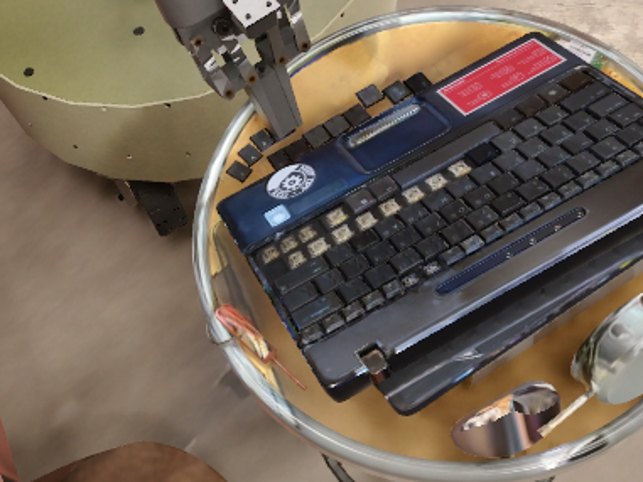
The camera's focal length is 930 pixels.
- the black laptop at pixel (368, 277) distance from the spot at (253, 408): 0.65 m
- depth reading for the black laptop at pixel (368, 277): 0.57 m
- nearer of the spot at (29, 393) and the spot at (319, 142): the spot at (319, 142)
